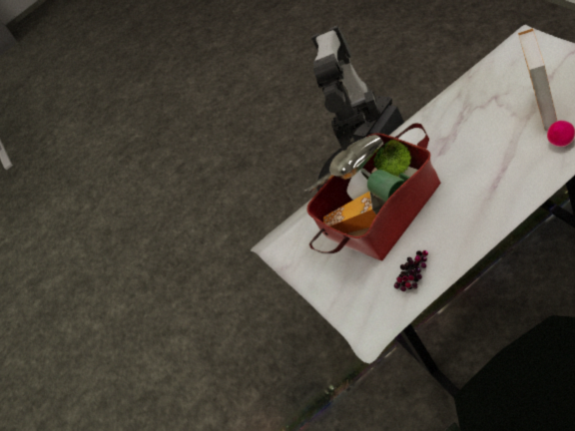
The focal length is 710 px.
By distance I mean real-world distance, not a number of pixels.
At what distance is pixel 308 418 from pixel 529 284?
1.006 m

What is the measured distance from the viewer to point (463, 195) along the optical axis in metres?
2.205

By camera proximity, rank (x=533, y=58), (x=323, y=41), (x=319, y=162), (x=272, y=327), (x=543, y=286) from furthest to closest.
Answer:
1. (x=319, y=162)
2. (x=272, y=327)
3. (x=543, y=286)
4. (x=323, y=41)
5. (x=533, y=58)

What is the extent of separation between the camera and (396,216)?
2167 millimetres

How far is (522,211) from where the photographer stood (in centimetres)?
207.3

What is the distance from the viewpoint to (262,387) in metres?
2.984

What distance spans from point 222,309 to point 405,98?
1.458 meters

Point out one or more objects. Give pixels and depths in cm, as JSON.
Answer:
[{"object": "green spiky plant ball", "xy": [395, 158], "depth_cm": 219.7}, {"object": "book box", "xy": [530, 54], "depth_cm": 207.7}, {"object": "shiny metal scoop", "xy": [366, 147], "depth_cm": 218.6}, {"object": "pink ball", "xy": [561, 132], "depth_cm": 210.1}]

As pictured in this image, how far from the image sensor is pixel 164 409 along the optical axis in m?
3.141

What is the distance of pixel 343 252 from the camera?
2.274 meters

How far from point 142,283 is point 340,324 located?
1.862 m

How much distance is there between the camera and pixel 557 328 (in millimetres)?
2118

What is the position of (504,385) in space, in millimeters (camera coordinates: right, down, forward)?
(637, 499, 2079)

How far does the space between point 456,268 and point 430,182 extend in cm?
31.3

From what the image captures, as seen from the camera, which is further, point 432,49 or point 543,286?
point 432,49

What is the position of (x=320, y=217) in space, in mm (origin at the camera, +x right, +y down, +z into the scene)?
(107, 8, 2270)

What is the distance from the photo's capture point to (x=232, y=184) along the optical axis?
390.8 centimetres
